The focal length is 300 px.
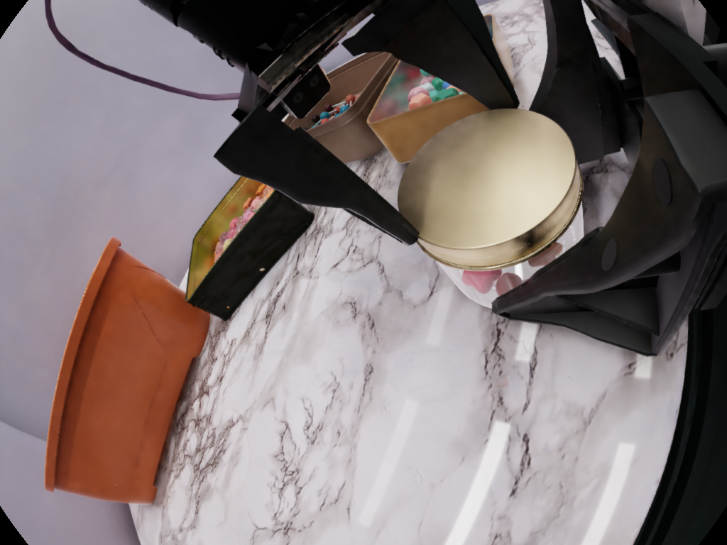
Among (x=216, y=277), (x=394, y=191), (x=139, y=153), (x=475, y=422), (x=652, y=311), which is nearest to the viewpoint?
(x=652, y=311)

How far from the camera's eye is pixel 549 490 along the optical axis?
0.086 metres

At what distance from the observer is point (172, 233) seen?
0.551m

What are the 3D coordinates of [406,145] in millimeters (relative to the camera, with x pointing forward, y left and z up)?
(232, -36, 107)

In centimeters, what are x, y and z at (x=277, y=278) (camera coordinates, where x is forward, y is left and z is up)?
(29.5, 8.8, -0.6)

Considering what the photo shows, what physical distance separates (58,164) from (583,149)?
773 mm

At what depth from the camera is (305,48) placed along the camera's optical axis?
0.082 meters

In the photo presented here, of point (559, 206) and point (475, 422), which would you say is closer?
point (559, 206)

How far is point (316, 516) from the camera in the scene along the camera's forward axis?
142 mm

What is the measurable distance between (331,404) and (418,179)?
146 mm

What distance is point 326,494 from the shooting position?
0.147 metres

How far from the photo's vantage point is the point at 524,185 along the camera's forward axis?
0.309ft

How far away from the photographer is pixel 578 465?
84 millimetres

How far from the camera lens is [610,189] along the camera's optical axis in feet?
0.418

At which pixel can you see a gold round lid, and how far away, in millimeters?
(453, 197), 113 millimeters

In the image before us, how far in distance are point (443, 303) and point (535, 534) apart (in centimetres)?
13.5

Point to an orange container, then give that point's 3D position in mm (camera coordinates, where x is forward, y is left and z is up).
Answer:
[121, 372], at (246, 274, -113)

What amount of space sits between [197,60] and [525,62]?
2.351ft

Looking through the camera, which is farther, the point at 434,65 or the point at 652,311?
the point at 434,65
